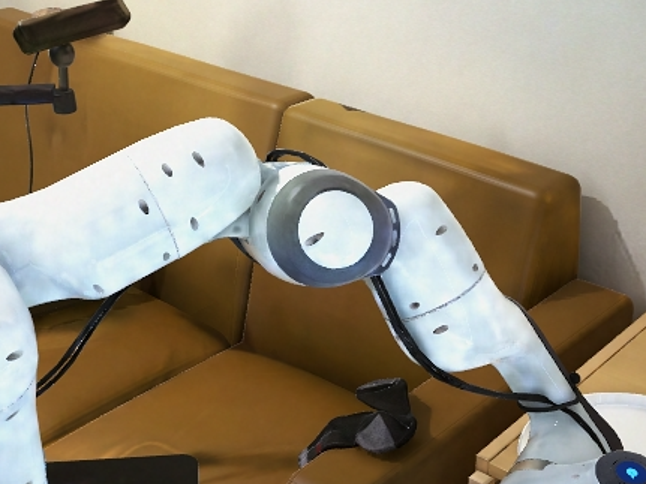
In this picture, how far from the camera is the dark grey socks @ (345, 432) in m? Roughly 1.66 metres
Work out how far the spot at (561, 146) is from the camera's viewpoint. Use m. Roughly 2.03 metres
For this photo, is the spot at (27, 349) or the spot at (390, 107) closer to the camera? The spot at (27, 349)
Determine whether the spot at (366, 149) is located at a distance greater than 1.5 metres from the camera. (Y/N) Y
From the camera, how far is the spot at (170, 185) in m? Roughly 1.10 metres
